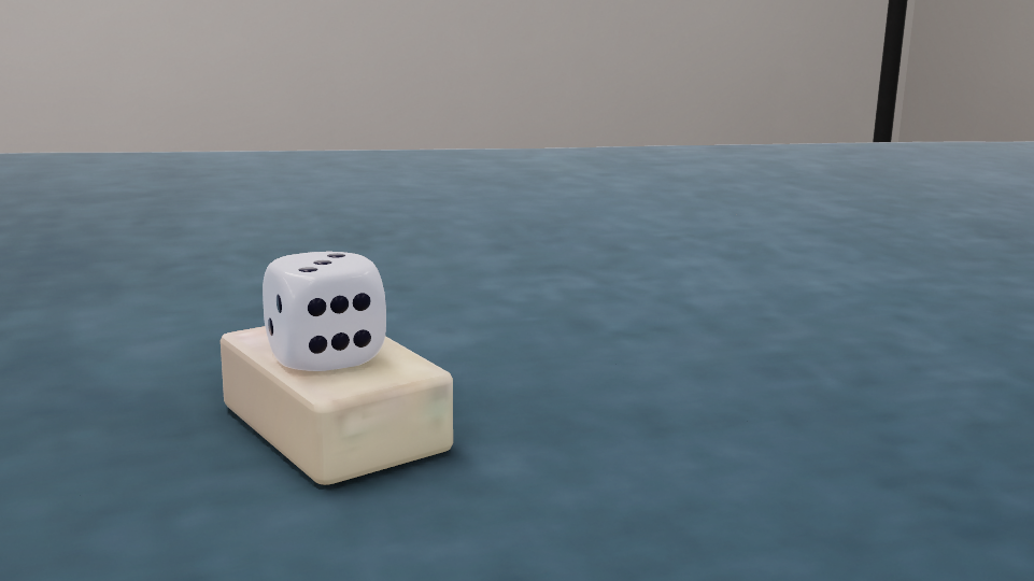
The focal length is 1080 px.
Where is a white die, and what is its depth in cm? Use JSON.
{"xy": [339, 312], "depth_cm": 17.9}
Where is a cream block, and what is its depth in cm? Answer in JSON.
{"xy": [308, 407], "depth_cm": 17.0}
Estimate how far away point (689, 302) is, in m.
0.282
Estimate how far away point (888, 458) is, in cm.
19.3
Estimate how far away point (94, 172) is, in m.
0.415
